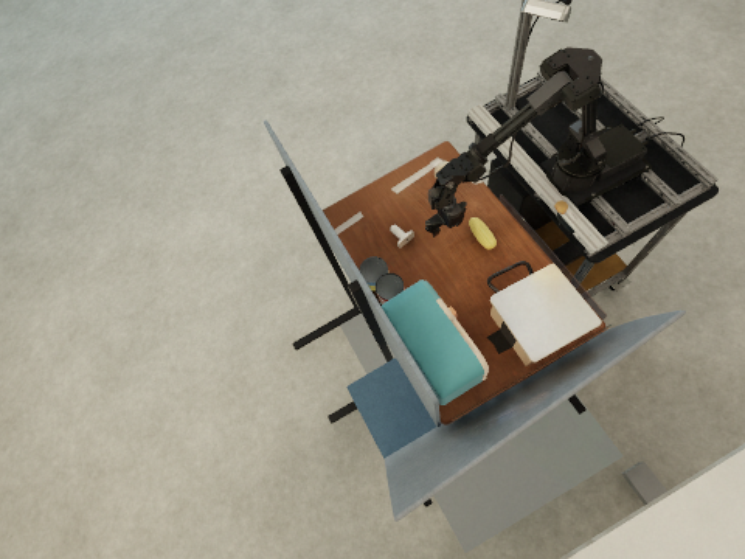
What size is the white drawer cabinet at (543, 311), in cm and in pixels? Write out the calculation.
Physical size ≈ 19.8 cm
Edges: (492, 341), (578, 292)
Size in the image = √((578 − 492)² + (341 − 292)²) = 99 px
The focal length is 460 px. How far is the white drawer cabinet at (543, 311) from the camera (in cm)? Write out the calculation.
Distance = focal length × physical size / size in the image = 460 × 19.8 / 99 = 92.0 cm
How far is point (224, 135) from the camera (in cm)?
223.0
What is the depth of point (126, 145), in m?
2.323
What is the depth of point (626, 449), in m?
1.419
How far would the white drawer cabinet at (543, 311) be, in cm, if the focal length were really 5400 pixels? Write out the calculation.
Distance = focal length × physical size / size in the image = 5400 × 19.8 / 99 = 1080.0 cm
